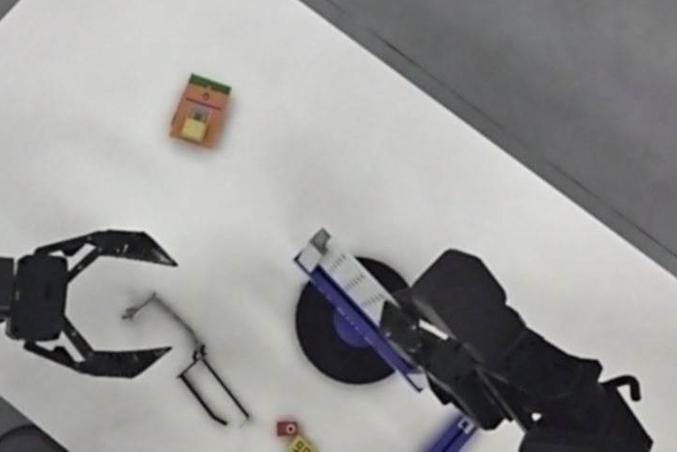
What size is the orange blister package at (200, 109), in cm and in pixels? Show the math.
True span ≈ 7.2 cm
Opposite edges: (189, 143), (208, 89)
Apparent span = √((208 - 189)² + (143 - 89)²) = 57 px
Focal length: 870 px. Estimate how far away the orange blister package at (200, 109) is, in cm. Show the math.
Depth = focal length · true span / apparent span = 870 · 7.2 / 57 = 109.9 cm
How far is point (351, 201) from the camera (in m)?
1.079
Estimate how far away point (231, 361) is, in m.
1.018
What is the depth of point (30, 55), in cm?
108.6
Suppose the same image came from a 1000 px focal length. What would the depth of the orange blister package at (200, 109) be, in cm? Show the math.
Depth = focal length · true span / apparent span = 1000 · 7.2 / 57 = 126.3 cm
